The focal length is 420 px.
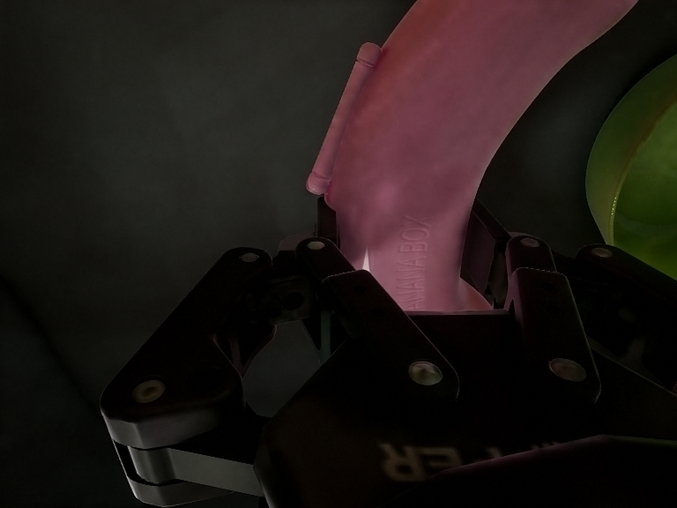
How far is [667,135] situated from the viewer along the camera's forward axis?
0.199m

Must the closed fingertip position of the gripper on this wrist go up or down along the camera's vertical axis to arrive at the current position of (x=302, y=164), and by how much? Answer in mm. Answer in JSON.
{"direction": "up", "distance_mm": 29}

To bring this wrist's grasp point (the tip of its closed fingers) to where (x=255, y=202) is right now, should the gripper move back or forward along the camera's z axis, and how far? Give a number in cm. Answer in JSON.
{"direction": "forward", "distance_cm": 4.7}

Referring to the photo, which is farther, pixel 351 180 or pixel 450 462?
pixel 351 180

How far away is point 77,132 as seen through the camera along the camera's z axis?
199 mm

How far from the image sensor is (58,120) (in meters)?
0.196

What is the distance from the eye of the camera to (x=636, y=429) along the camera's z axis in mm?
72

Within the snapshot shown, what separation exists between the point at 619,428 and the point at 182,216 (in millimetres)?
204

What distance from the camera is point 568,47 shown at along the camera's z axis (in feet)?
0.410

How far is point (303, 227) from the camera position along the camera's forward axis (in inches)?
8.85

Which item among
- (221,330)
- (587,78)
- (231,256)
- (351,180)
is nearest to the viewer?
(221,330)

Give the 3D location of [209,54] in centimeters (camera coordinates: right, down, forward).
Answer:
(-5.6, -8.6, 18.2)

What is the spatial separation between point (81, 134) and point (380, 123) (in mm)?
152

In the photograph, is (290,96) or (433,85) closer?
(433,85)

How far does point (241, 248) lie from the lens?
0.119 m

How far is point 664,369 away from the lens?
108 mm

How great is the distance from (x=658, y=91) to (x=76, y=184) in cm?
25.9

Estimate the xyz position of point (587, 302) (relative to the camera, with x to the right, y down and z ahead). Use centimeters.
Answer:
(7.2, 1.4, 12.2)

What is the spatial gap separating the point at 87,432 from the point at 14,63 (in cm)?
23.3

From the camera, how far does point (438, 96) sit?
0.123 meters

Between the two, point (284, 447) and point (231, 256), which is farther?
point (231, 256)

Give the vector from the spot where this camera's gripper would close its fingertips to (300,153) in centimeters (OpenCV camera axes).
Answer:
(-4.1, -3.3, 3.4)

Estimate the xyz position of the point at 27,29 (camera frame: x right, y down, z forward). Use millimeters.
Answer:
(-130, -94, 177)

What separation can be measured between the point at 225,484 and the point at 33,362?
0.792 ft

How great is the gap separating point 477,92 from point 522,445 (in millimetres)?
96

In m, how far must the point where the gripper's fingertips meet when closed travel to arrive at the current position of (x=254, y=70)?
0.089

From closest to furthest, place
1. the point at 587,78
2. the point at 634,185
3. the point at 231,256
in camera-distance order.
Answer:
the point at 231,256, the point at 587,78, the point at 634,185
